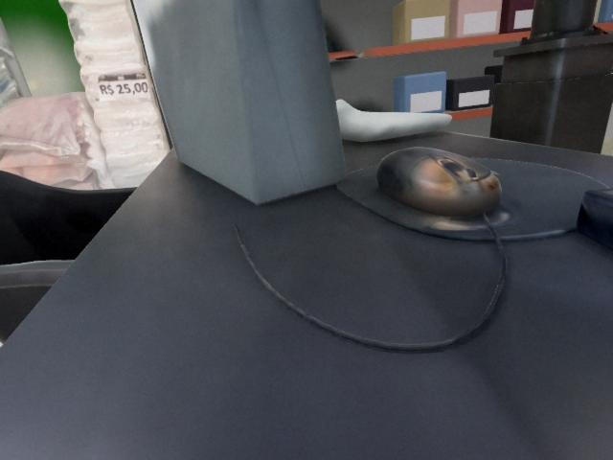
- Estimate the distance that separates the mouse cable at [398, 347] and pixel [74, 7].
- 1792 mm
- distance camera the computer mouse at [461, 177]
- 210 mm
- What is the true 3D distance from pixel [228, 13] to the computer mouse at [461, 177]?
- 211 mm
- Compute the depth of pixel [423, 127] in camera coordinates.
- 514 mm
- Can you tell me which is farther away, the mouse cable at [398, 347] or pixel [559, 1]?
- pixel [559, 1]
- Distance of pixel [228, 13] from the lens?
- 259 mm
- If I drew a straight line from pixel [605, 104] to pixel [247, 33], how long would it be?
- 759 mm
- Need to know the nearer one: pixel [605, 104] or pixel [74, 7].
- pixel [605, 104]
